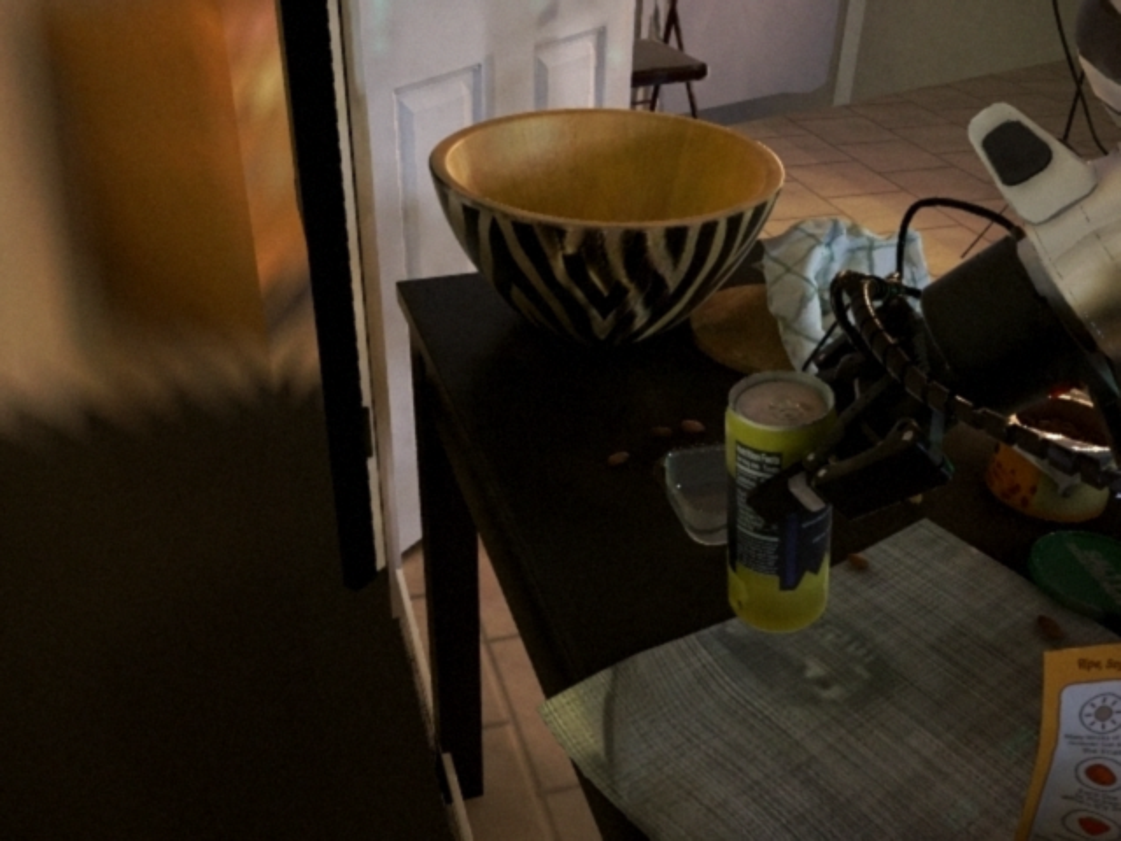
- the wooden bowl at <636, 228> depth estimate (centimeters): 82.5
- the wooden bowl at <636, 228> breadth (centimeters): 26.0
